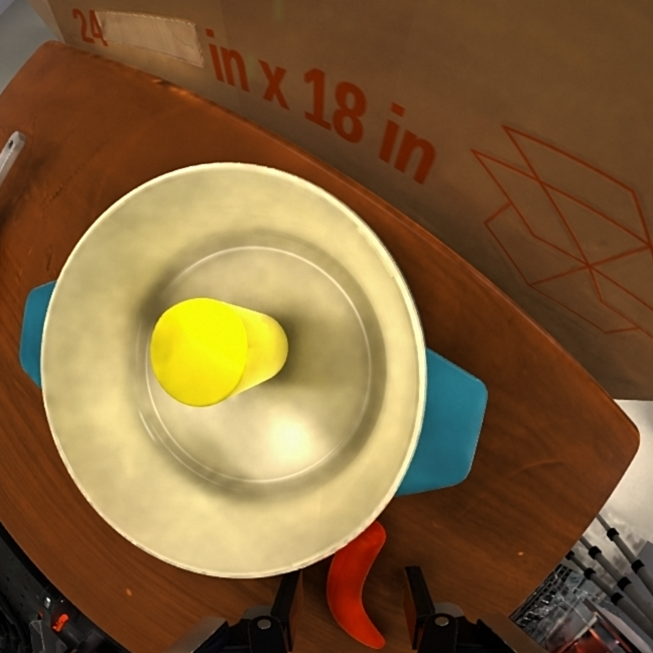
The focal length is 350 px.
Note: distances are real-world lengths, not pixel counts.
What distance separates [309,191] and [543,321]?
0.188 m

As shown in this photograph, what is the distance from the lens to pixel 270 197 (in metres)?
0.101

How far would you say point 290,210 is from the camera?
0.348ft

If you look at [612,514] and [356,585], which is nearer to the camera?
[356,585]

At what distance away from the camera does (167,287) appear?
0.142 meters

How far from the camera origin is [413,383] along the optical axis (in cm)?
8.3

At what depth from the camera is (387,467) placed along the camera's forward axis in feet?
0.289

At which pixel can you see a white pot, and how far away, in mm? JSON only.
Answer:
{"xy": [295, 455], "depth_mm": 135}

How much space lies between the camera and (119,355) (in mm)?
130

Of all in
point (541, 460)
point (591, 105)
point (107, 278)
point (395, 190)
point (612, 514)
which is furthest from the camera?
point (612, 514)

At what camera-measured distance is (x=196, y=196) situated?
10.1 cm

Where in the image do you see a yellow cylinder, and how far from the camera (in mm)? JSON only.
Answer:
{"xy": [237, 350], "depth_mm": 82}

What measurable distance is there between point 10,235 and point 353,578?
278mm

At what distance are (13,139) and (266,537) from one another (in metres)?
0.258

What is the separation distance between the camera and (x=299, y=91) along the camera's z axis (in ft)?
0.489

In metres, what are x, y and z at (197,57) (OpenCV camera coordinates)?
(-0.082, -0.164, 0.157)

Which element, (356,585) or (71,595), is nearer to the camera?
(356,585)

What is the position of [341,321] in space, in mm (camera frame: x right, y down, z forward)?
(6, -2, 137)

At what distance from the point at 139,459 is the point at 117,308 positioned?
0.061 m
